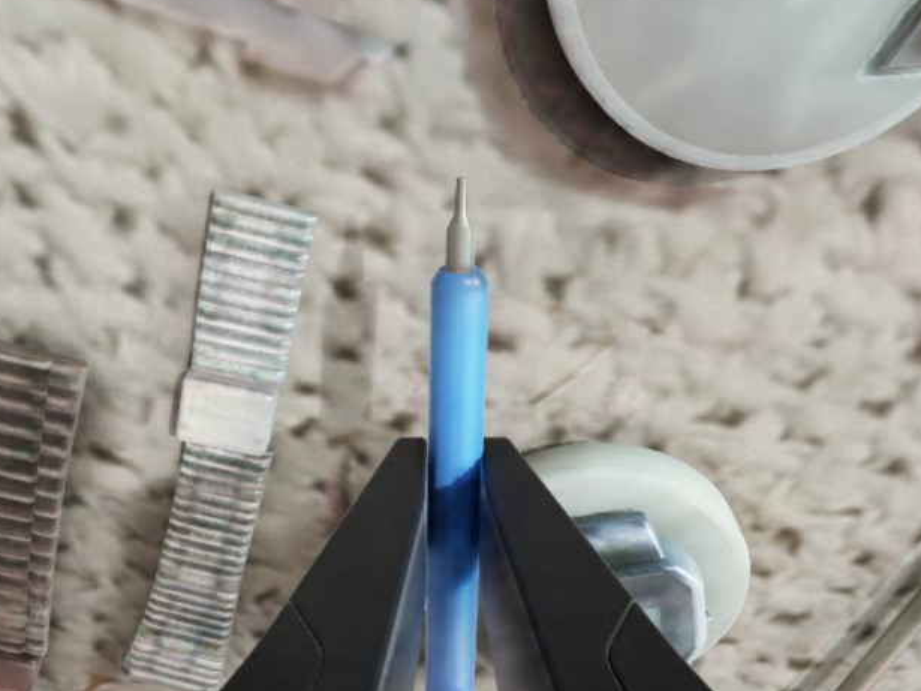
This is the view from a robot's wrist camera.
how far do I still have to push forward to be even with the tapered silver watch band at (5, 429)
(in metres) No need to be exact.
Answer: roughly 0.02 m
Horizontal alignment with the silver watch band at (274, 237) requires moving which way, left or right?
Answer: left
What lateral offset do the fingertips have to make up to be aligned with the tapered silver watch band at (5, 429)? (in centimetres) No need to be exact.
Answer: 7 cm left
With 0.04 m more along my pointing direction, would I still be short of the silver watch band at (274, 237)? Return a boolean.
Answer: false
